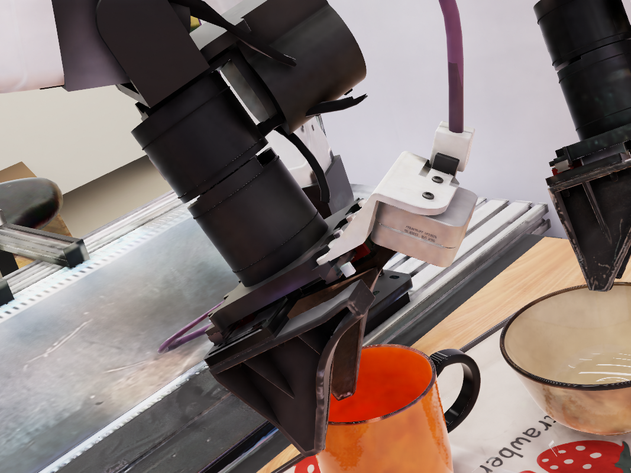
The camera's distance to pixel (124,280) comes out to 1056 millimeters.
When pixel (227,119) and pixel (3,359) are compared by distance to the camera, the closer is pixel (227,119).
A string stretched from pixel (227,119) to pixel (320,161) would measure 273 millimeters.
Relative to the camera, pixel (320,161) sits at a depth of 722 millimeters.
Comparing how far pixel (122,80) and pixel (523,421) are from the camera, the farther is pixel (523,421).
Relative to the camera, pixel (17,77) sits at a depth of 403 millimeters.
